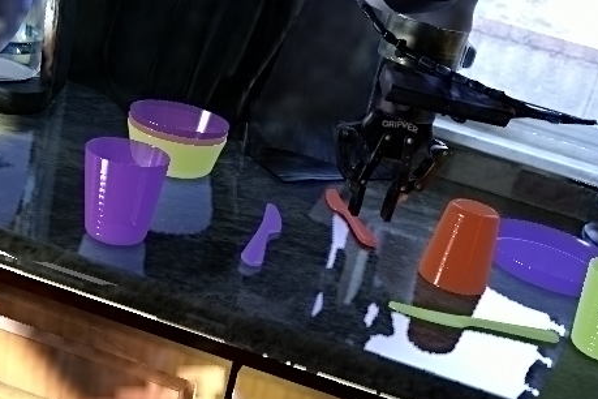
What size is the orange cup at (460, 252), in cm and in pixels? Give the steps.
True span ≈ 10.0 cm
Opposite edges: (448, 290), (477, 202)
Span in the image = √((477 − 448)² + (290 − 202)²) = 93 px
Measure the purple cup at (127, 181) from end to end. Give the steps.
True span ≈ 10.5 cm
Opposite edges: (127, 138), (127, 244)
Span in the image = 244 − 138 = 106 px
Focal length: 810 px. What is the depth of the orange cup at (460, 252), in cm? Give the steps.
Distance = focal length × true span ÷ span in the image = 810 × 10.0 ÷ 93 = 87.1 cm
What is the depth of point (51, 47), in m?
1.048
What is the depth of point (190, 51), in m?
1.179
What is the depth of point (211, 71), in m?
1.221
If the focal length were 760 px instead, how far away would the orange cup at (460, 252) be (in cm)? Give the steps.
Distance = focal length × true span ÷ span in the image = 760 × 10.0 ÷ 93 = 81.7 cm
